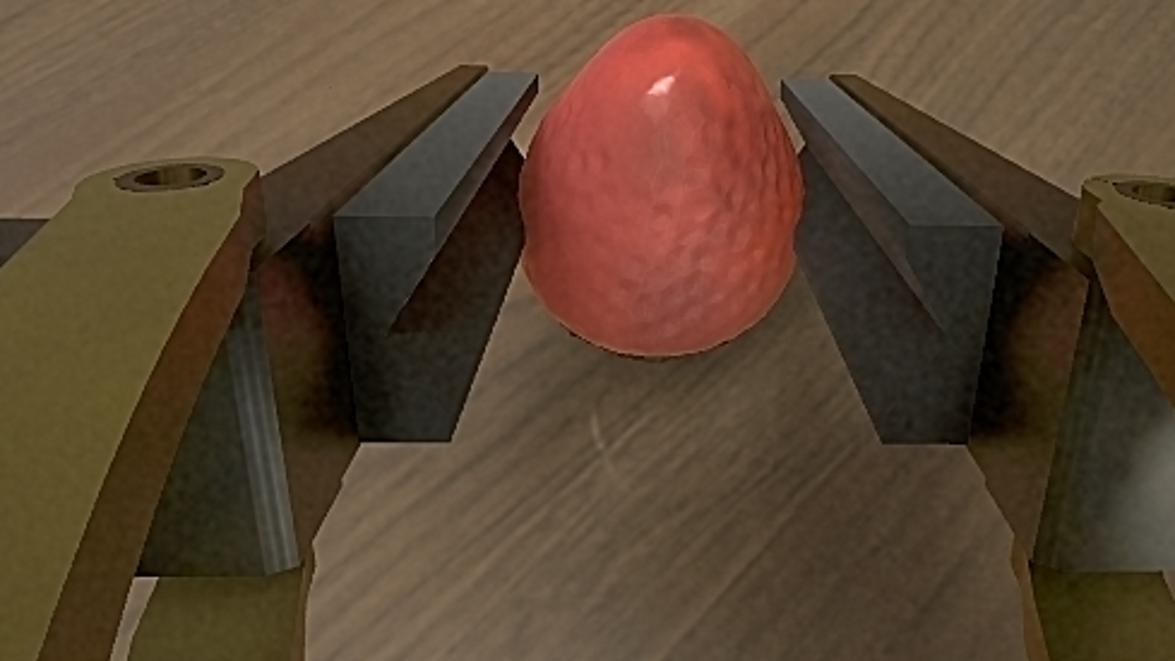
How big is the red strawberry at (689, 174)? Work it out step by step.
Actual size ≈ 4.3 cm
Endpoints: (550, 314), (771, 93)
Size in pixels = √((771 − 550)² + (314 − 93)²) = 313 px
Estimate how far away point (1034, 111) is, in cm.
24.2
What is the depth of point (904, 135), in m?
0.092
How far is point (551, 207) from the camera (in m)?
0.107
